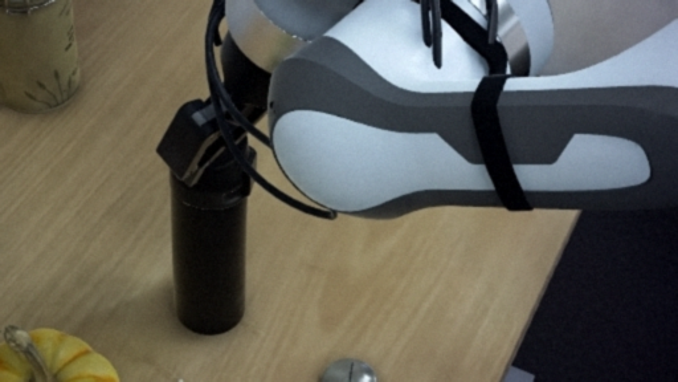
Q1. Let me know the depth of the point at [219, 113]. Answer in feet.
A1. Close to 2.8 feet.

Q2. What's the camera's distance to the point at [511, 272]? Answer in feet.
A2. Approximately 4.2 feet.

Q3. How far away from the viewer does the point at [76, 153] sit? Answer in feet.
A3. Roughly 4.3 feet.

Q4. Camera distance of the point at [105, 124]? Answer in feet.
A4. Roughly 4.4 feet from the viewpoint.

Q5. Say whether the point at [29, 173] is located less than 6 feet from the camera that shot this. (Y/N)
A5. Y

